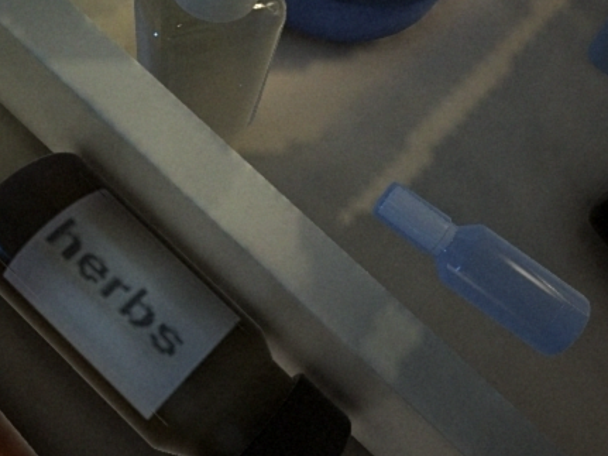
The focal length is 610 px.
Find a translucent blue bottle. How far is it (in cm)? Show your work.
Pixel: (504, 278)
Edges: (449, 244), (578, 335)
Size in the image = sqrt((578 - 449)**2 + (335 - 244)**2) = 158 px
Real size ~ 4.9 cm
Distance = focal length * real size / size in the image = 610 * 4.9 / 158 = 18.9 cm
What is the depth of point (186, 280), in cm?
16.2
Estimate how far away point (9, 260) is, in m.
0.154
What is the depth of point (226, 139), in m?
0.219
